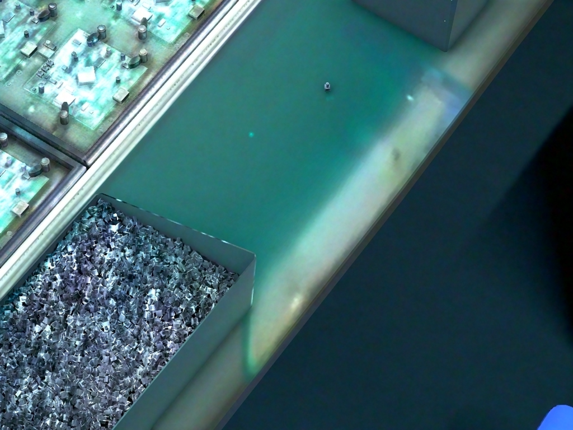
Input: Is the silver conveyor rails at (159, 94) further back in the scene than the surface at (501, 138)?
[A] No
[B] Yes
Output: A
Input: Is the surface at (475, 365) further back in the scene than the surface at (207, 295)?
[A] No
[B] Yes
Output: B
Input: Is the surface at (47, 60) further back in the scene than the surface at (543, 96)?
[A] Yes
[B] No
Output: B
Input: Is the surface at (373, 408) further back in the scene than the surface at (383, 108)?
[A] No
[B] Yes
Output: B
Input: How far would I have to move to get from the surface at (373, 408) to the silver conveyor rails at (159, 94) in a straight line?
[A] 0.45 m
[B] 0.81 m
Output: B
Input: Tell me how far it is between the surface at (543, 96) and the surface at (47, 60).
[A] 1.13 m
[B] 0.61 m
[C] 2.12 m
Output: A
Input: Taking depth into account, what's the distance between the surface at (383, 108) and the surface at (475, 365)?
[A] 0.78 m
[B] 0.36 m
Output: A
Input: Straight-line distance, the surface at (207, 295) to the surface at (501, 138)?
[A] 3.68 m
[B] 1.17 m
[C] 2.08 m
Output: B
